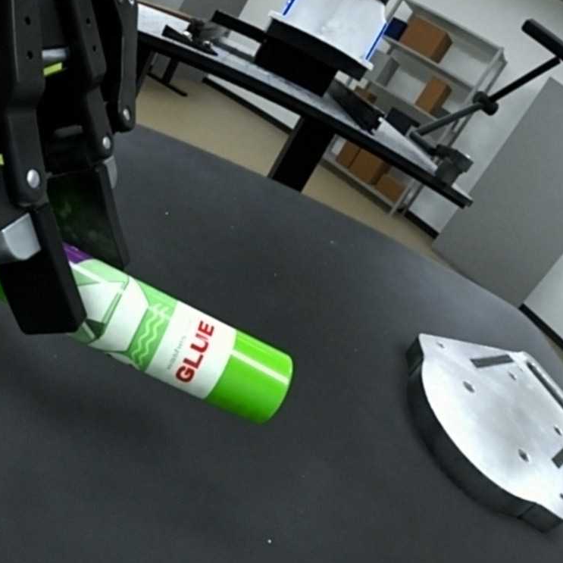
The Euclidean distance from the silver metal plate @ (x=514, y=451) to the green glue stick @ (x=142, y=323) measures 27.5 centimeters.
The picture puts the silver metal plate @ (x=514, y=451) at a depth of 27.6 centimeters.
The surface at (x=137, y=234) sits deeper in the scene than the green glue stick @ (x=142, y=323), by 17.7 centimeters.
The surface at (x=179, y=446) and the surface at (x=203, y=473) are 1.6 centimeters apart.
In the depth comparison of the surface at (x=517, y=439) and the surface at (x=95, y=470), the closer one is the surface at (x=95, y=470).
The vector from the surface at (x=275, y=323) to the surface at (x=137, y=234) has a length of 11.6 centimeters.
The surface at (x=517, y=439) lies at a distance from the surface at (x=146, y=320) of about 29.1 centimeters.
